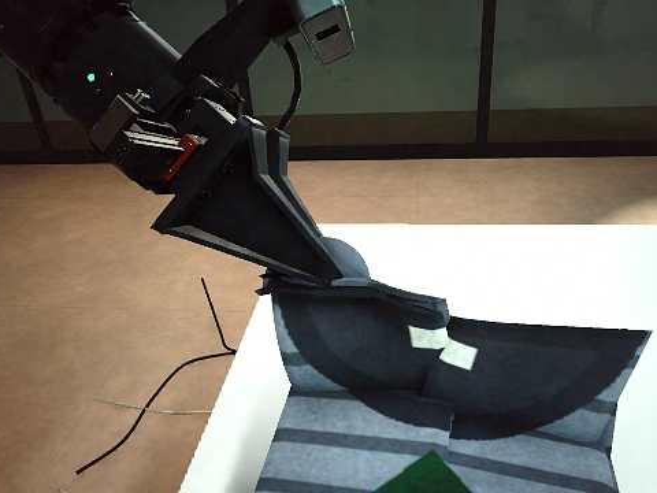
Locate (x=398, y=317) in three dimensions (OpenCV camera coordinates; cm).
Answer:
(3.2, 3.2, 27.0)

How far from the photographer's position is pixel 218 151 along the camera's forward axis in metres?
0.236

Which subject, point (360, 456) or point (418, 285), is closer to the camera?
point (360, 456)

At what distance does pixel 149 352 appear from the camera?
164.6cm

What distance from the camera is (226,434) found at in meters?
0.381

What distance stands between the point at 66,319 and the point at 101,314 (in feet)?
0.347

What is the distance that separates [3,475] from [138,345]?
46.6 centimetres

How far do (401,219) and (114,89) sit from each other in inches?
78.70

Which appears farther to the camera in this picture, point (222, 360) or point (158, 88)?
point (222, 360)

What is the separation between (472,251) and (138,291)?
1.569 metres

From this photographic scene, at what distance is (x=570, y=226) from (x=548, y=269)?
0.282ft

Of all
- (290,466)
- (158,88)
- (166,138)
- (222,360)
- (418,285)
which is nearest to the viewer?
(166,138)

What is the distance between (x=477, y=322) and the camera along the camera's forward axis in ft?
0.866

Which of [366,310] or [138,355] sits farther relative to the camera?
[138,355]

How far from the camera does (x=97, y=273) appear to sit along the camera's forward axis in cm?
204.1

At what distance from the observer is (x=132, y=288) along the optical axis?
1.941m

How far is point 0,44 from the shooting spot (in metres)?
0.266

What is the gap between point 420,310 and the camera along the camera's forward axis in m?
0.262

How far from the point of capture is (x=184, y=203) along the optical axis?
0.240m

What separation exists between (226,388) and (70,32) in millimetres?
254

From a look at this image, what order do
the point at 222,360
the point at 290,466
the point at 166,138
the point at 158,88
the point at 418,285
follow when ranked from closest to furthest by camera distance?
the point at 166,138 → the point at 158,88 → the point at 290,466 → the point at 418,285 → the point at 222,360

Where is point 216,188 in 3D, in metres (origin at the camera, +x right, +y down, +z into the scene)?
(-0.049, -0.026, 0.262)

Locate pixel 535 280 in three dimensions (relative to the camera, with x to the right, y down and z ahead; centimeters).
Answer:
(17.8, 2.9, 50.6)
